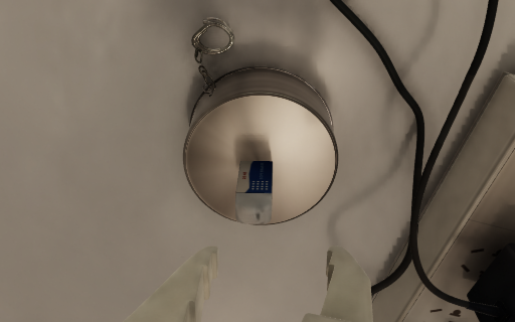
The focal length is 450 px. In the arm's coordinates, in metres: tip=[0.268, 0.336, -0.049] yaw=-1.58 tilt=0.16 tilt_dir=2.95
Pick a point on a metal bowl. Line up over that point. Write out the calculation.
Metal bowl: at (265, 113)
Spot straight below the gripper: (264, 209)
Error right in the image ≈ 0.000 m
Error up in the image ≈ 0.027 m
Image right, in the arm's axes = (cos(yaw), sin(yaw)) = (cos(-1.58), sin(-1.58)) = (-0.009, -1.000)
Image up, in the arm's axes = (-sin(yaw), cos(yaw)) = (1.000, -0.009)
Move = error right · image right + error up · image up = 0.000 · (-0.009, -1.000) + 0.027 · (1.000, -0.009) = (0.027, 0.000) m
New position = tip + move = (0.268, 0.336) + (0.027, 0.000) = (0.295, 0.336) m
Distance to move = √(0.027² + 0.000²) = 0.027 m
Already lined up (within 0.02 m)? 0.027 ≥ 0.02, so no
